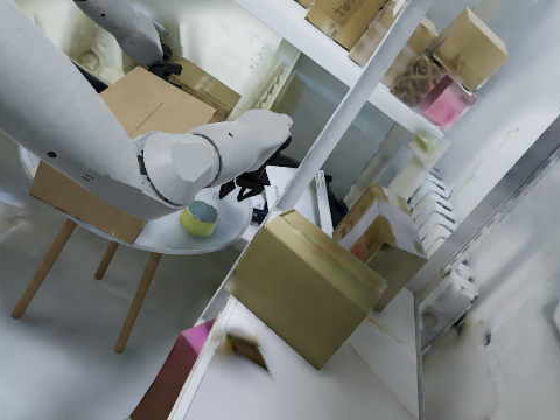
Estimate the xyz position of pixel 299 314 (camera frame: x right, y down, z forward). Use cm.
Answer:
(2.9, 15.4, 77.1)

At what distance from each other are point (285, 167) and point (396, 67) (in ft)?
1.841

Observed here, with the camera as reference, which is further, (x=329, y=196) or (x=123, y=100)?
(x=329, y=196)

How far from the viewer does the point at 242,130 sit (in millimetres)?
929

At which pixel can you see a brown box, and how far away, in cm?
(298,308), 76.9 cm

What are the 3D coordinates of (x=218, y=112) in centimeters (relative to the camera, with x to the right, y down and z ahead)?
(-19.5, -31.3, 169.4)

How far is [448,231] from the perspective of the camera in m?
1.395

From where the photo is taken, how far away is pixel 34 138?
0.602 metres

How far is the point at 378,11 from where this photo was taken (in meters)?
1.318

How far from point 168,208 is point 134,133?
46.9cm

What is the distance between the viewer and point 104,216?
43.33 inches

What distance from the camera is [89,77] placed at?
1777 mm

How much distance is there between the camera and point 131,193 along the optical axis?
690 millimetres

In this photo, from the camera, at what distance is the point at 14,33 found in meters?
0.558

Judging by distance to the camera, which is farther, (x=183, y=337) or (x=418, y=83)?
(x=418, y=83)

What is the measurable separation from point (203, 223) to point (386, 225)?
0.478 meters

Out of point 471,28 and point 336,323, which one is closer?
point 336,323

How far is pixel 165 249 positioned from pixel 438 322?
65.6 centimetres
